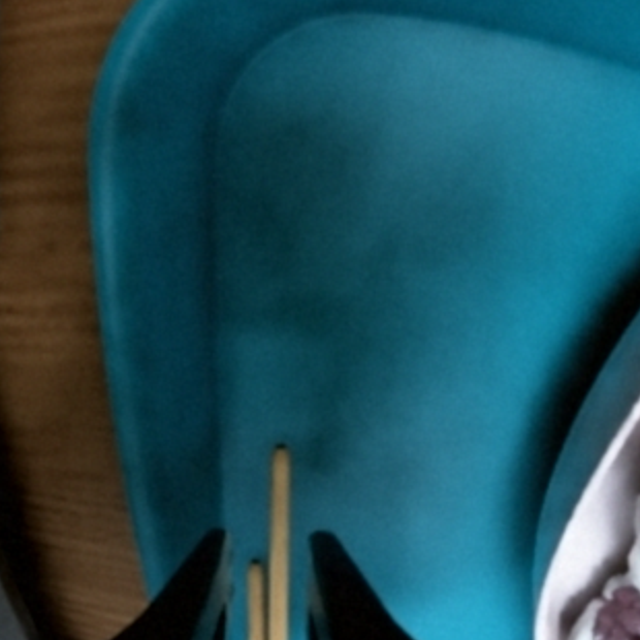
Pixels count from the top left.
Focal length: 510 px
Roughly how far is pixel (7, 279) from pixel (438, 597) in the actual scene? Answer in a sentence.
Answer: As the crow flies, pixel (7, 279) to pixel (438, 597) is 13.8cm.
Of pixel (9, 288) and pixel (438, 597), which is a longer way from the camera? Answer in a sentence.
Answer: Out of pixel (9, 288) and pixel (438, 597), the one further from the camera is pixel (438, 597).
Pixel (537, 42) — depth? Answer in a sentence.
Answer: The distance between the lens and pixel (537, 42) is 7.8cm.
